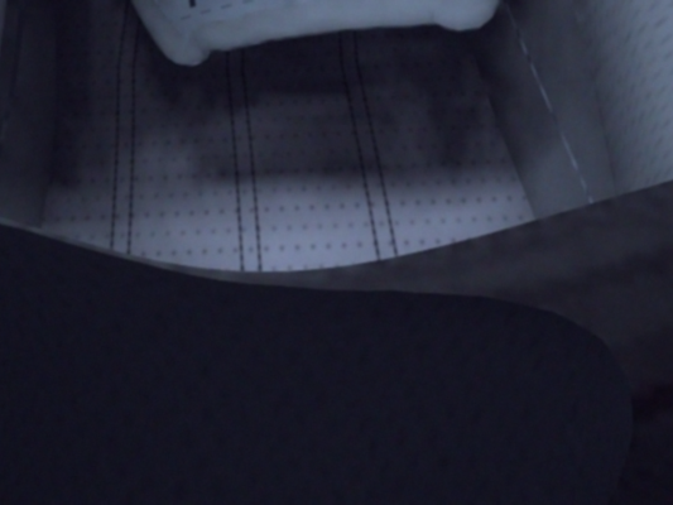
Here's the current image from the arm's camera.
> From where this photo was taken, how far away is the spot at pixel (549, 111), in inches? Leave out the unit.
4.3
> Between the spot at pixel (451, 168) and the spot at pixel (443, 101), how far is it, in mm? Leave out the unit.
12
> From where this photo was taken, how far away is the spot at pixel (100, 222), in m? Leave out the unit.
0.113
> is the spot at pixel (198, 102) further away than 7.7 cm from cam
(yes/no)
yes
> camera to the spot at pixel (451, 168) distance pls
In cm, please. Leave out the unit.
11.6
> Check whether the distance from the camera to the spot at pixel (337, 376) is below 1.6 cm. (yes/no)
no
